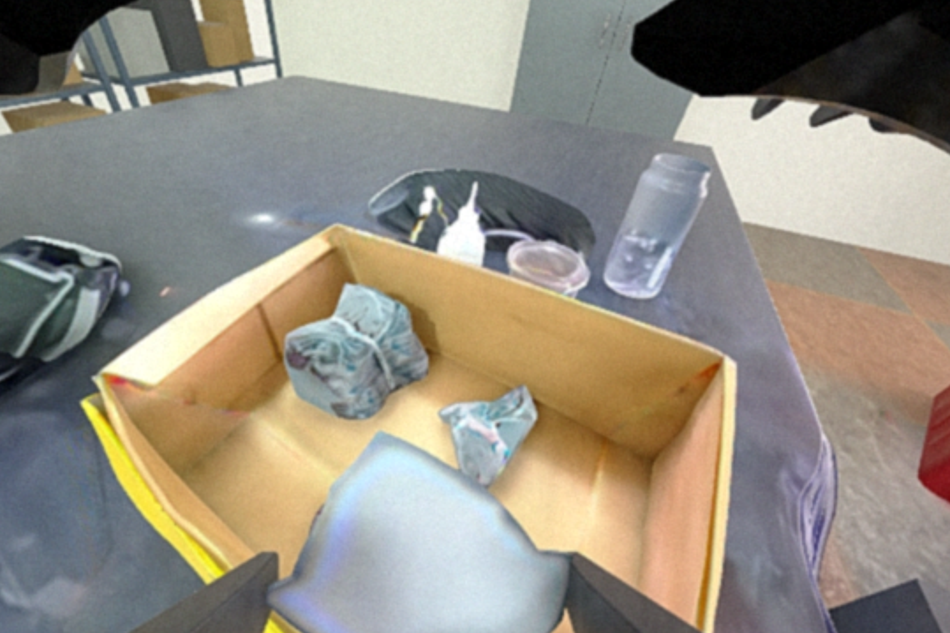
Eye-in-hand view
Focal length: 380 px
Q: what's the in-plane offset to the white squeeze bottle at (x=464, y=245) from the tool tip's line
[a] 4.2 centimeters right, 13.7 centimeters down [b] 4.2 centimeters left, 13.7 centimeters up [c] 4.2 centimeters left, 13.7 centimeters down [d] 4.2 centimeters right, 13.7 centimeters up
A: d
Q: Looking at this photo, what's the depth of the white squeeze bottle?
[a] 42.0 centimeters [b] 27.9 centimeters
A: a
